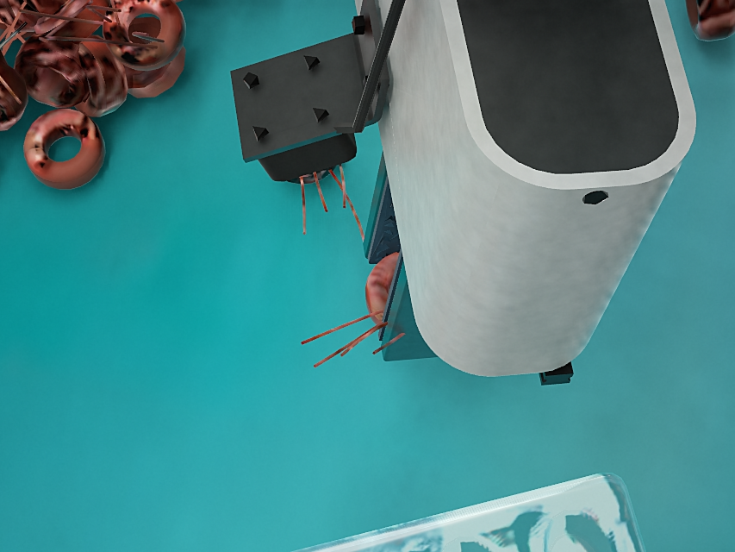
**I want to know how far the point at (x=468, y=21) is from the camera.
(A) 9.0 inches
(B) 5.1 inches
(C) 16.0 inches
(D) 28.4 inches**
C

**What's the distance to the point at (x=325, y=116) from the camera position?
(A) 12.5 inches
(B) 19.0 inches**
B

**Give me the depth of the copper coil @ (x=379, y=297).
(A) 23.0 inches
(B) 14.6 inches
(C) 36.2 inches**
A

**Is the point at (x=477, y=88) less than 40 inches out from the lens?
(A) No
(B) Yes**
B

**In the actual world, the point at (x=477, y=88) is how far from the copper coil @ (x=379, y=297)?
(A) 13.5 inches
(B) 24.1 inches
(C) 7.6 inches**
C

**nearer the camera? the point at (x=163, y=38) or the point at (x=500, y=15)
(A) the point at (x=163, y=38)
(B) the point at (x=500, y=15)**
B

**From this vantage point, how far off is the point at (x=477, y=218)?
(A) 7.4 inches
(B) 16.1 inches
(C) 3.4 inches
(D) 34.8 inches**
B

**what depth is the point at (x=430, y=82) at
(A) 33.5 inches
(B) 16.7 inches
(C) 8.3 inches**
B

